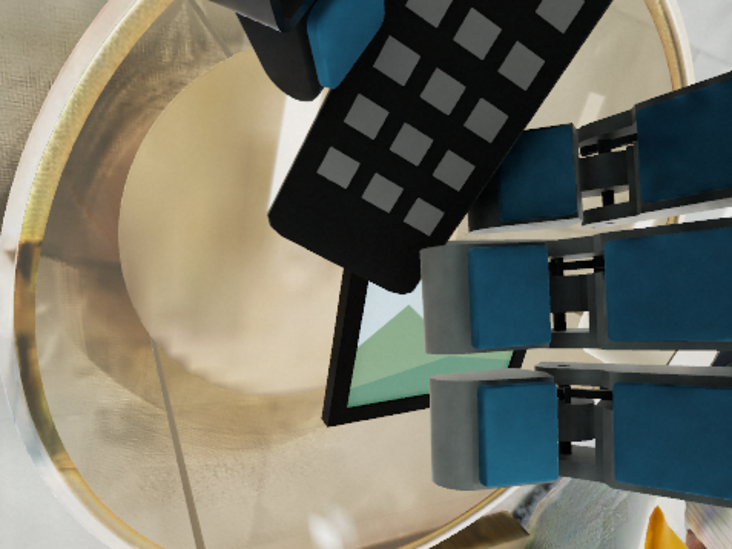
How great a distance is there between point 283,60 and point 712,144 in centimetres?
9.3

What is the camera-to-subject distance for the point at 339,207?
0.411 ft

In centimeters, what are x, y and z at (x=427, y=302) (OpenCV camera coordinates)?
(1.4, 0.7, 11.3)

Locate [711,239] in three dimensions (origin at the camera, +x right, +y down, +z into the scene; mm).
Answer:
(67, -6, 101)

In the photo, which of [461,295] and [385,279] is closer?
[461,295]

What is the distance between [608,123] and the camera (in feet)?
0.44

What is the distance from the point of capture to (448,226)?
0.429ft

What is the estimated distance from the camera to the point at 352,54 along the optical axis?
0.347 feet

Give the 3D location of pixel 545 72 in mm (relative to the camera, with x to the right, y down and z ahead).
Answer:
(40, -45, 120)

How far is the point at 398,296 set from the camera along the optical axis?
1.220 ft

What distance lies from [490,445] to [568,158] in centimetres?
7.4

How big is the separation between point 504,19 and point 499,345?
7.1 centimetres

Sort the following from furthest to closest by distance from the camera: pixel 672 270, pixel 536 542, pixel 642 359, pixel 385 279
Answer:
pixel 536 542
pixel 642 359
pixel 385 279
pixel 672 270

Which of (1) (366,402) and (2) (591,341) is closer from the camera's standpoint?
(2) (591,341)

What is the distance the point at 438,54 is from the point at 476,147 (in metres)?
0.02

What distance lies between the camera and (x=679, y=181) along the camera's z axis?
4.64 inches

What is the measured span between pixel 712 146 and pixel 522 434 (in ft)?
0.24

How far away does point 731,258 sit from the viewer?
99 millimetres

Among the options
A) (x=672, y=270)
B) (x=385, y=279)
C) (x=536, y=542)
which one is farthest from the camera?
(x=536, y=542)

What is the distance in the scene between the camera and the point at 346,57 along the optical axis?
10.4 centimetres

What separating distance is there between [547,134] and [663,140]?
25 millimetres

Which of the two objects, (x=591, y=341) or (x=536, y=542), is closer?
(x=591, y=341)

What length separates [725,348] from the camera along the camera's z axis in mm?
101
